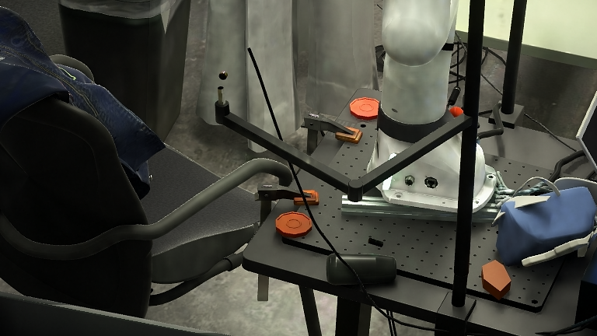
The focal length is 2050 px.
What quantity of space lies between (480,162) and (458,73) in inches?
60.81

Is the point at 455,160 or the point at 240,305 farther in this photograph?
the point at 240,305

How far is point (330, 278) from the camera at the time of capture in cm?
335.0

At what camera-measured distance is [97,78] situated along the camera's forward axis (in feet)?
15.582

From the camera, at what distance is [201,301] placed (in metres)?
4.496

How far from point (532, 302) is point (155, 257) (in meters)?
0.785

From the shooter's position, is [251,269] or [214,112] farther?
[214,112]

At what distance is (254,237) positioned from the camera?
3.474 m

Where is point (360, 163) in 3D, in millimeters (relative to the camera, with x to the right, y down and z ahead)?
(110, -8, 3638)

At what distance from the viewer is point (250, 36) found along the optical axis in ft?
15.115

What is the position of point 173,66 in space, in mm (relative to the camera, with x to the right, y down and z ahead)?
(-297, -242, 4888)

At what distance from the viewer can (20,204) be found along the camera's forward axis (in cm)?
377.4

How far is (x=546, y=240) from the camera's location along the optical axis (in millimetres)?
3363

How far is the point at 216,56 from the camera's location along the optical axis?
4764mm

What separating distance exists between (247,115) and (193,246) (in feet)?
3.328

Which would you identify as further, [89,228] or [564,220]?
[89,228]

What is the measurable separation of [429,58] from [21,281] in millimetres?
1024
